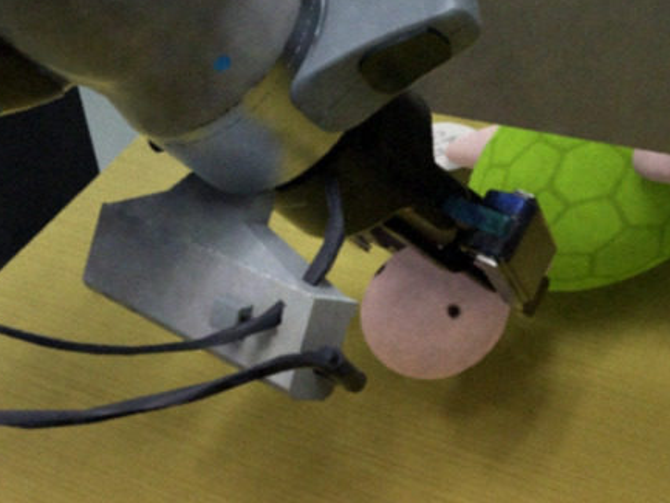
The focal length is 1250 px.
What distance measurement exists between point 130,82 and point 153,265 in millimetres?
92

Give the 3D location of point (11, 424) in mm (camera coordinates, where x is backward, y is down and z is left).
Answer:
(-350, 49, 92)

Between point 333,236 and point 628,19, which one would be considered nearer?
point 333,236

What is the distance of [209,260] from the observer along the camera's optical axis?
457mm

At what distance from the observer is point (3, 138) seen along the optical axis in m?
0.89

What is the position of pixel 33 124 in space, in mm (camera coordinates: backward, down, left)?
(-916, -94, 224)

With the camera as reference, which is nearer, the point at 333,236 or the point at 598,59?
the point at 333,236

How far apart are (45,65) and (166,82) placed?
46 mm

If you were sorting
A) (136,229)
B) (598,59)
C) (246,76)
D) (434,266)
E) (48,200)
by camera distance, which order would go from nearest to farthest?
(246,76), (136,229), (598,59), (434,266), (48,200)

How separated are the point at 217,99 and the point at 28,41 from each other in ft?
0.21

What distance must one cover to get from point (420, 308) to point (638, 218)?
0.12 m

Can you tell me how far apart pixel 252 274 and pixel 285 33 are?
8.5cm

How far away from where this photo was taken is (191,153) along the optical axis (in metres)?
0.44

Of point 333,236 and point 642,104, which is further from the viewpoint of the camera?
point 642,104

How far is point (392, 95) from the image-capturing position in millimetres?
444

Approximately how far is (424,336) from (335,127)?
0.466 ft

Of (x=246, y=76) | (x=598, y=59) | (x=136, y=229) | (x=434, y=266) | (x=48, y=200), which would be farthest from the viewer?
(x=48, y=200)

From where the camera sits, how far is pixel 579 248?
595 millimetres

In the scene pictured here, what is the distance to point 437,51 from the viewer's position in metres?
0.43

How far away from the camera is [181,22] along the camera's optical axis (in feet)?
1.29

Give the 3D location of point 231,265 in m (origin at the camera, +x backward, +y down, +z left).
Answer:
(-0.449, 0.005, 0.037)

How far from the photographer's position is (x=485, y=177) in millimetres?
618

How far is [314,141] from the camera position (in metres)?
0.45
